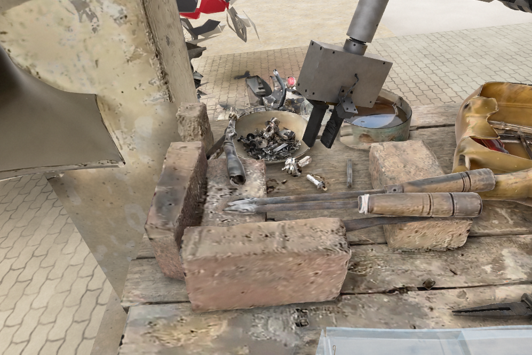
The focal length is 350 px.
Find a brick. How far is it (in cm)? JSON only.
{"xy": [279, 248], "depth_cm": 42.3}
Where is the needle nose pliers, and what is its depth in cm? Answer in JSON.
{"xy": [525, 303], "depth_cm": 43.3}
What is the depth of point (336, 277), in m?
0.439
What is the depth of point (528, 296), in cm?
43.7
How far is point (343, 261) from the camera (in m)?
0.420
